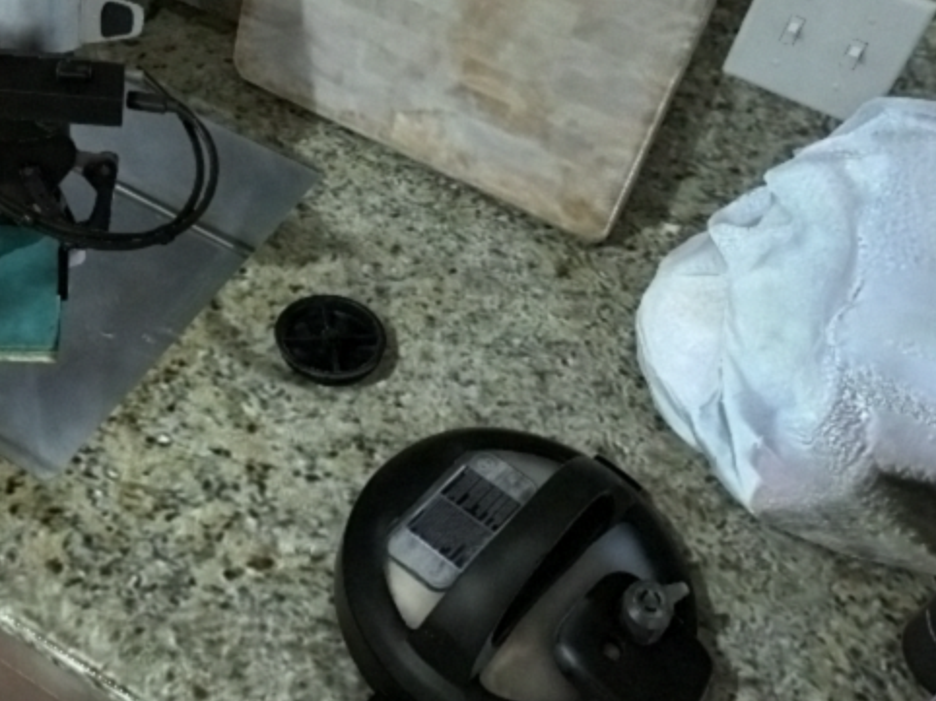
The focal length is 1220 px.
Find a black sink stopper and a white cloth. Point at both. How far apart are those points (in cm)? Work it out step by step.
Black sink stopper: at (321, 327), depth ≈ 91.9 cm
White cloth: at (797, 383), depth ≈ 79.6 cm
Offset in the image plane ≈ 30.9 cm
Depth offset = 91.9 - 79.6 = 12.3 cm
Distance = sqrt(offset in the image plane^2 + depth offset^2) = sqrt(30.9^2 + 12.3^2) = 33.3 cm
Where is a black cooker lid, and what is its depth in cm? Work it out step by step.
Pixel: (490, 639)
Opposite edges: (334, 603), (696, 603)
Size in the image = 696 - 334 = 362 px
True size ≈ 22.3 cm
Depth = focal length * true size / size in the image = 1220 * 22.3 / 362 = 75.2 cm
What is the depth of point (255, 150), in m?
1.108
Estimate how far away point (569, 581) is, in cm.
74.1
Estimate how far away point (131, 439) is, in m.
0.839
